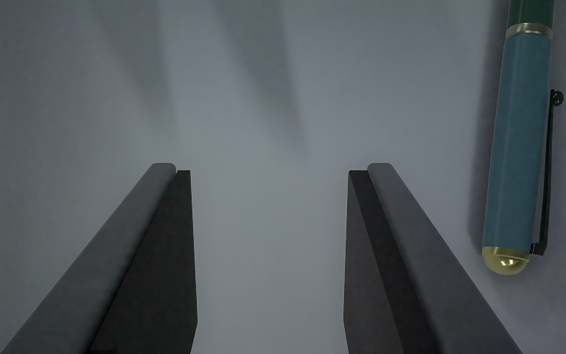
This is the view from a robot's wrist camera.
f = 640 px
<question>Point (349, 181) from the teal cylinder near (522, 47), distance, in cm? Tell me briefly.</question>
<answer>Somewhere around 8.2 cm.</answer>
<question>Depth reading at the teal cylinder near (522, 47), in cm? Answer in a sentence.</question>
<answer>It's 15.9 cm away.</answer>
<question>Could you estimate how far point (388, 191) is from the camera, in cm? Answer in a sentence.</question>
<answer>It's roughly 9.1 cm from the lens.</answer>
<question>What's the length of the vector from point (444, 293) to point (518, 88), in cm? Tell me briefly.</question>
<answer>Looks like 10.7 cm.</answer>
